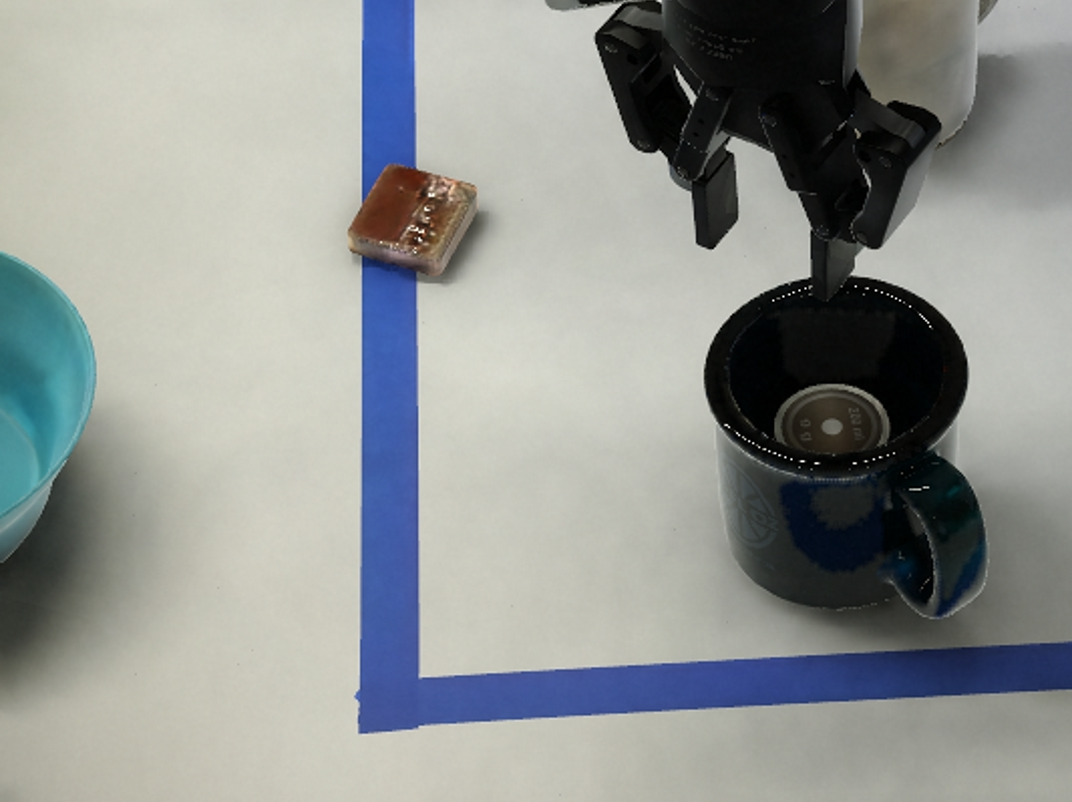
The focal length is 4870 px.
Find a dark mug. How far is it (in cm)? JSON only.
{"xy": [793, 545], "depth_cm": 193.4}
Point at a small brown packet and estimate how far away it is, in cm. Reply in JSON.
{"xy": [421, 228], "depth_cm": 208.8}
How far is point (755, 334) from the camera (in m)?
1.947
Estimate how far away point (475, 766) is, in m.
1.916
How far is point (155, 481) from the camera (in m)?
2.019
